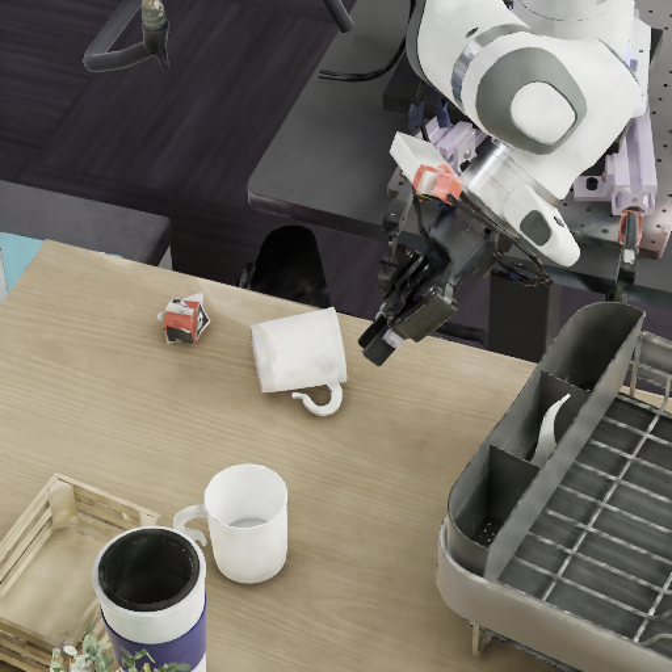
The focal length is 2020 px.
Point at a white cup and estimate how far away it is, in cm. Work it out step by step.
Pixel: (232, 505)
Edges: (208, 484), (284, 560)
Size in the image = √((284 - 208)² + (560 - 484)²) = 107 px
Real size ≈ 9.8 cm
Distance from the camera = focal length · real size / size in the image = 2020 · 9.8 / 107 = 185.0 cm
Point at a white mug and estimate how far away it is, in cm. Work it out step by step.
Pixel: (294, 352)
Edges: (291, 316), (310, 412)
Size in the image = √((310 - 291)² + (412 - 316)²) = 98 px
Real size ≈ 9.2 cm
Distance from the camera = focal length · real size / size in the image = 2020 · 9.2 / 98 = 189.6 cm
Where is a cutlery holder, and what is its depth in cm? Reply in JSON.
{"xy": [505, 498], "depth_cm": 172.5}
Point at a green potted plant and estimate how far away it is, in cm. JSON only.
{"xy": [92, 649], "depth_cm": 152.2}
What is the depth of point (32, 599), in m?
1.770
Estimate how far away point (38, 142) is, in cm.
337.5
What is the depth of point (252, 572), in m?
1.768
